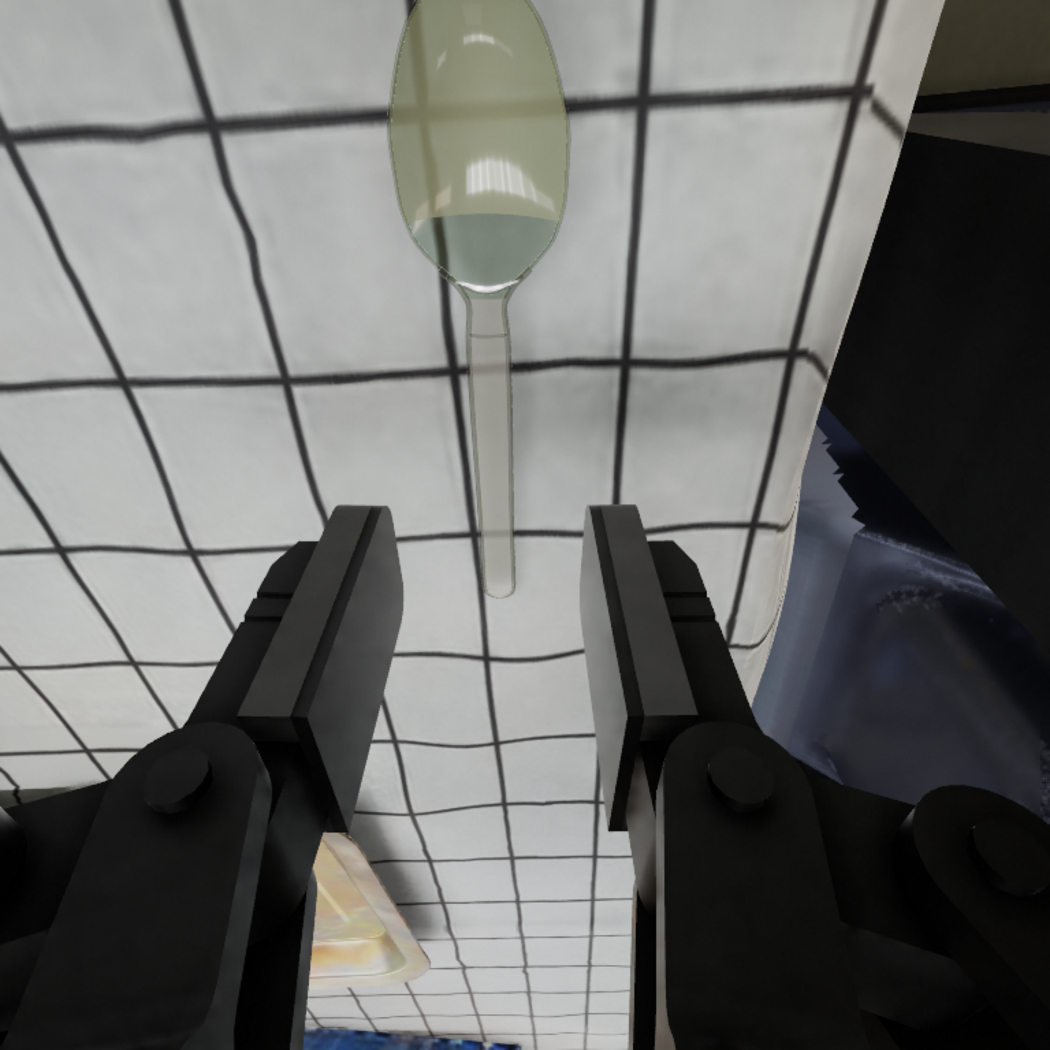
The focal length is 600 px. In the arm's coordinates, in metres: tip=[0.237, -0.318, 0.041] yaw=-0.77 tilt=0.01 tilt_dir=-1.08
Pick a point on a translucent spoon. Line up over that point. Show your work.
Translucent spoon: pixel (492, 122)
Spot straight below the gripper: (498, 408)
Gap right in the image ~ 0.000 m
Gap up in the image ~ 0.052 m
Image right, in the arm's axes = (cos(yaw), sin(yaw)) = (cos(-0.77), sin(-0.77)) = (0.718, -0.696)
Image up, in the arm's axes = (-sin(yaw), cos(yaw)) = (0.696, 0.718)
Move = gap right * image right + gap up * image up = 0.000 * (0.718, -0.696) + 0.052 * (0.696, 0.718) = (0.036, 0.037) m
New position = tip + move = (0.237, -0.318) + (0.036, 0.037) = (0.273, -0.281) m
Distance to move = sqrt(0.036**2 + 0.037**2) = 0.052 m
Lined up already (within 0.02 m)? 0.052 >= 0.02, so no
